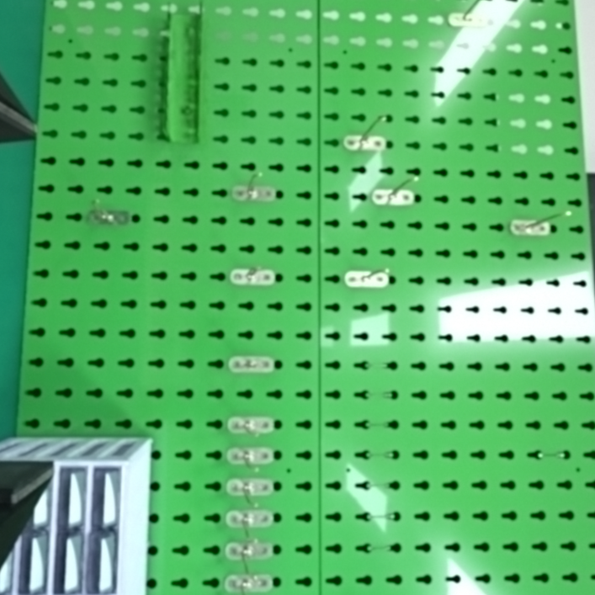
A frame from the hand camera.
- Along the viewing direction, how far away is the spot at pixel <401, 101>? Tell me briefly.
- Depth: 799mm.
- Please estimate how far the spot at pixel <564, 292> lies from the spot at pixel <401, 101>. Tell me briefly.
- ~454mm
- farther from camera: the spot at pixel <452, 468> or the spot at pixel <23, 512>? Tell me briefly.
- That's the spot at pixel <452, 468>.
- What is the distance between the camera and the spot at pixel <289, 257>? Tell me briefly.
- Somewhere near 731mm.
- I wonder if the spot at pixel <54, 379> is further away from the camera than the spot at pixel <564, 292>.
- No.
